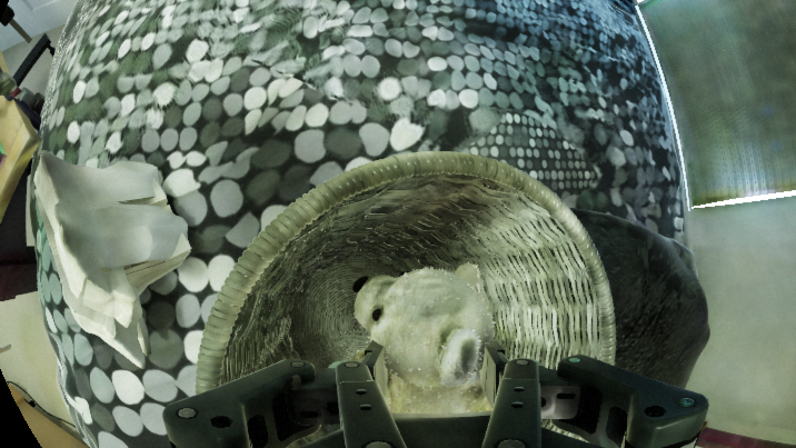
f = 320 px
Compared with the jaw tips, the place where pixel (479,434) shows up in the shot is lower.
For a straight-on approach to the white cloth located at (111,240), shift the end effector 25.4 cm to the left and 4.6 cm up.
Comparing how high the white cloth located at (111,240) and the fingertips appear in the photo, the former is higher.
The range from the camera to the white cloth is 16.2 cm.
